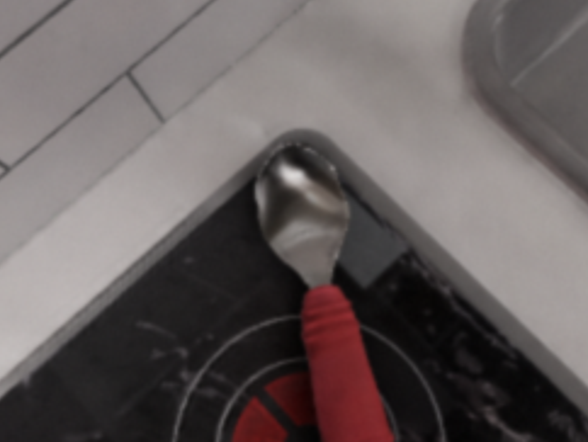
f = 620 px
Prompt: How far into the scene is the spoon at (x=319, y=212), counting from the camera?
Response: 22.4 centimeters

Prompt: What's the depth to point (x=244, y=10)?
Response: 23.6 centimeters

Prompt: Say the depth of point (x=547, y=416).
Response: 19.3 centimeters

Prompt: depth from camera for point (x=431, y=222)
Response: 22.3 centimeters

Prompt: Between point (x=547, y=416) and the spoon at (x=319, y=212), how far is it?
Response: 10.5 centimeters

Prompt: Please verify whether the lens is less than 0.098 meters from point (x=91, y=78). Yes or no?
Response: no

